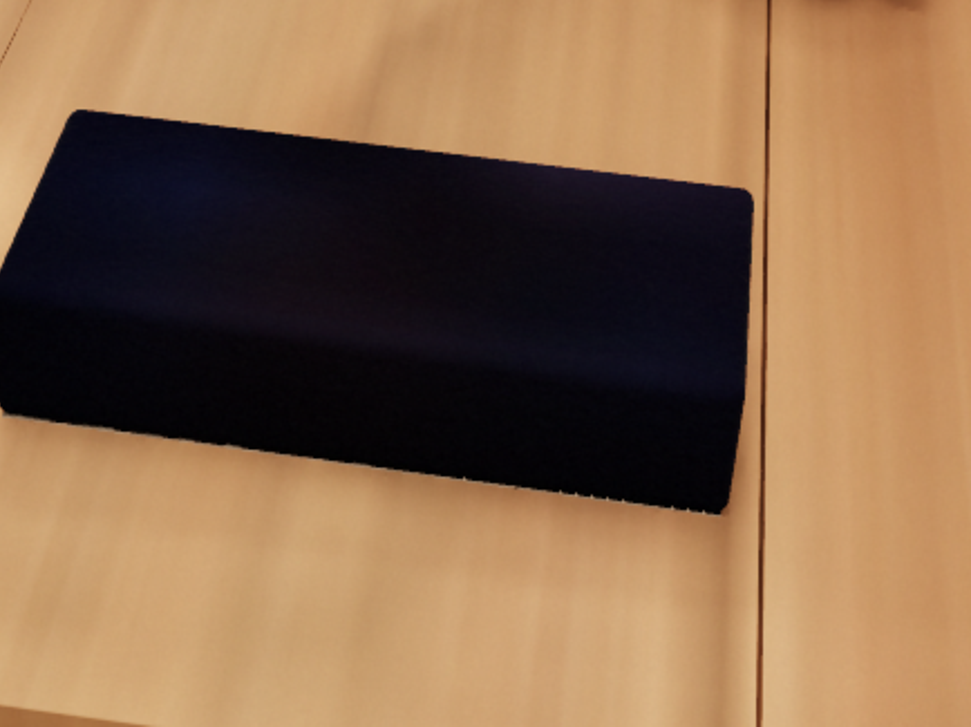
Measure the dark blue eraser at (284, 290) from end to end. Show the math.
Actual size ≈ 12.4 cm
Opposite edges: (7, 252), (746, 354)
Apparent size = √((746 - 7)² + (354 - 252)²) = 746 px
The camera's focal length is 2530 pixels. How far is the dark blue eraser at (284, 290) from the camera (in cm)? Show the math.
Distance = focal length · actual size / apparent size = 2530 · 12.4 / 746 = 42.1 cm
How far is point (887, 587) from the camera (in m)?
0.41
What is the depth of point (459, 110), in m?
0.52
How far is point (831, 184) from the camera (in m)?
0.50
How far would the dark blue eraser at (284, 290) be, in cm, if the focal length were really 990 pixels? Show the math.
Distance = focal length · actual size / apparent size = 990 · 12.4 / 746 = 16.5 cm
